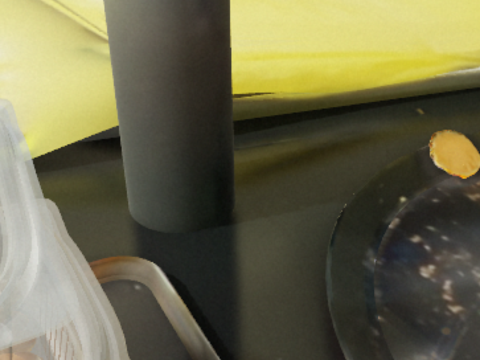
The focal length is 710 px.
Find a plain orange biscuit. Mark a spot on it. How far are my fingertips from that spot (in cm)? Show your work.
Where the fingertips would meet: pixel (289, 249), depth: about 12.8 cm
Plain orange biscuit: pixel (454, 146), depth: about 52.7 cm
Forward = object depth - fingertip depth = 52.7 - 12.8 = 39.9 cm
Right of the fingertips: about 11.8 cm
Down from the fingertips: about -4.7 cm
Distance = sqrt(forward^2 + right^2 + down^2) = sqrt(39.9^2 + 11.8^2 + (-4.7)^2) = 41.9 cm
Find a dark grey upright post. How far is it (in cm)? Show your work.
Pixel: (176, 24)
Opposite edges: (110, 57), (231, 53)
Apparent size = sqrt((231 - 110)^2 + (57 - 53)^2) = 121 px
Physical size: about 7.0 cm
Distance from the camera = focal length * physical size / apparent size = 710 * 7.0 / 121 = 41.1 cm
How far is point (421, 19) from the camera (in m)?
0.684
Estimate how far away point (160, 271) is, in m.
0.401
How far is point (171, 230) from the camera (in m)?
0.454
